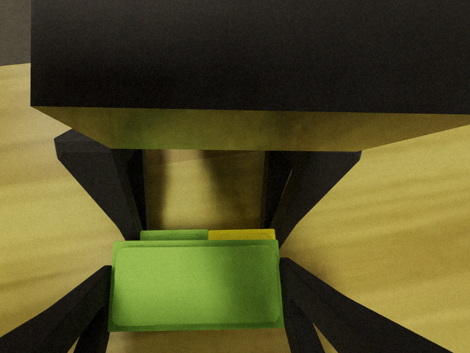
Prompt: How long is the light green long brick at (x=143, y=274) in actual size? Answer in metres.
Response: 0.060 m.

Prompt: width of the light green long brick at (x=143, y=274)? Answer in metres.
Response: 0.031 m.

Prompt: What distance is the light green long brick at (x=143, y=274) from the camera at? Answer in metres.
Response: 0.102 m.

